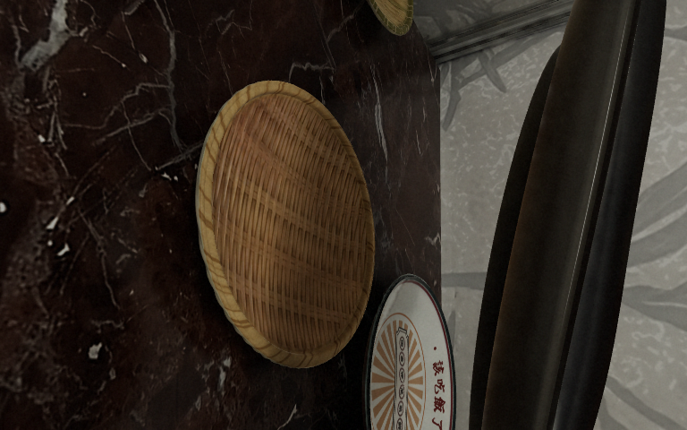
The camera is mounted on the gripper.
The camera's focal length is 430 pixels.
Can you tell how far the point at x=6, y=331 is from the camera?
A. 15.0 centimetres B. 25.0 centimetres
Answer: A.
What's nearer the camera in this picture, the woven round plate near x=262, y=162 or the white plate near x=410, y=401?
A. the white plate B. the woven round plate
Answer: B.
How far does the camera sit from the point at x=131, y=233?
A. 5.4 centimetres B. 19.5 centimetres C. 10.2 centimetres D. 2.8 centimetres
Answer: B.
